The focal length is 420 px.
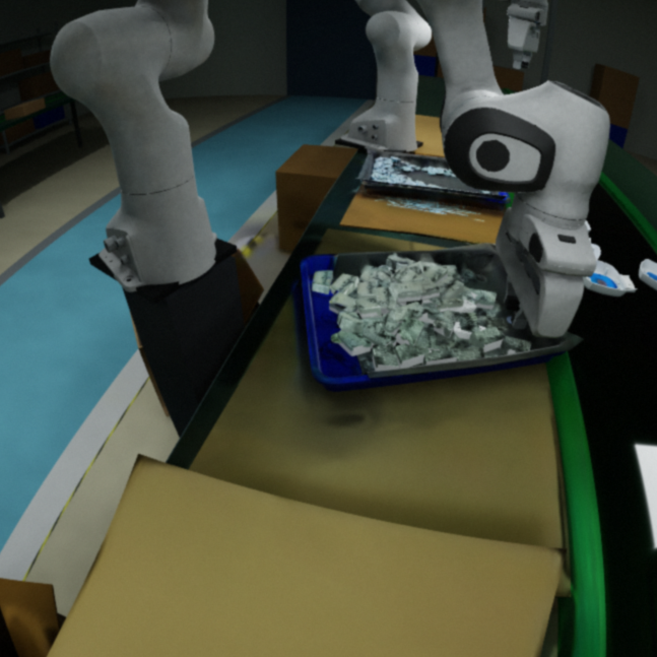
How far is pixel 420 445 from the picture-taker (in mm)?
385

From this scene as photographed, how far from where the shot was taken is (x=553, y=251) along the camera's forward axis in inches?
14.28

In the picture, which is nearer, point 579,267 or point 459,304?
point 579,267

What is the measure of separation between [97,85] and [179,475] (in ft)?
1.31

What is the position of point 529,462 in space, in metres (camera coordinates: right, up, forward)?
(0.198, -0.133, 0.364)

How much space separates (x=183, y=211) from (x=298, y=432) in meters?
0.34

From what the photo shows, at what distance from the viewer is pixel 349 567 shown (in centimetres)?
25.9

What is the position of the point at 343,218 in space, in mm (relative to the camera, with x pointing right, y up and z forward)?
(28, 201, 745)

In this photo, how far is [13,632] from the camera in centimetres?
38.8

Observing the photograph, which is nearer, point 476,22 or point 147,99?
point 476,22

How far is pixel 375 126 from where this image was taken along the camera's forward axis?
102.5cm

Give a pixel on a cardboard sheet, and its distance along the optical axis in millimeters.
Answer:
[436,227], 729 millimeters

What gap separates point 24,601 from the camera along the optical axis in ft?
1.42

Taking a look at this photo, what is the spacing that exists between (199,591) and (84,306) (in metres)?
1.82

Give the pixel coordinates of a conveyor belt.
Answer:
(600, 562)

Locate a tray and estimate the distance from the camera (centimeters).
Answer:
[402,193], 81.6 centimeters

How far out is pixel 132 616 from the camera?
231mm

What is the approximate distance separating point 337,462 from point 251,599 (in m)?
0.16

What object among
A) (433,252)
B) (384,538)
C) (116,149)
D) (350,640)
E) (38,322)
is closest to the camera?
(350,640)

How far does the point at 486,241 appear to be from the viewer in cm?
69.9
